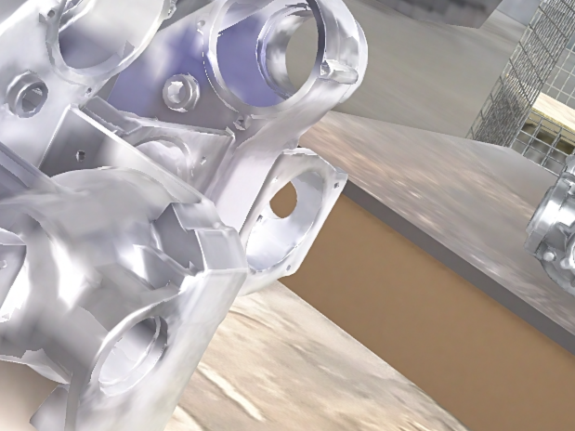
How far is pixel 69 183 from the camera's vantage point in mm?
993

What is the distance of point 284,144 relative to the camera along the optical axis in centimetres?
129.3

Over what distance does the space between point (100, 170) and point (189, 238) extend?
0.098 metres

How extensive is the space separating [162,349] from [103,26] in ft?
0.927

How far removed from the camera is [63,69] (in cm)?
103.2

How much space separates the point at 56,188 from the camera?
97.7cm

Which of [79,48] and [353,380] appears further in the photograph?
[353,380]

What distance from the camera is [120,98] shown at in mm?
1304

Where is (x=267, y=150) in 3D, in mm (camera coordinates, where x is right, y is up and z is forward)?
(-19, 59, 1284)

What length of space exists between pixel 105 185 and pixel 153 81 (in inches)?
12.37

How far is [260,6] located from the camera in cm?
129.1

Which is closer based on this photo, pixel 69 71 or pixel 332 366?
pixel 69 71

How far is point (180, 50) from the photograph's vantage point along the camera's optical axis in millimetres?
1271

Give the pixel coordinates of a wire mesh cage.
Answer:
[518, 128]

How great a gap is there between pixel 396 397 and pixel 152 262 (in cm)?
50.4

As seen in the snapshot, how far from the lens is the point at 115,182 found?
39.10 inches

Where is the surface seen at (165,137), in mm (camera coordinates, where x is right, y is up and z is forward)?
(-100, 64, 1158)
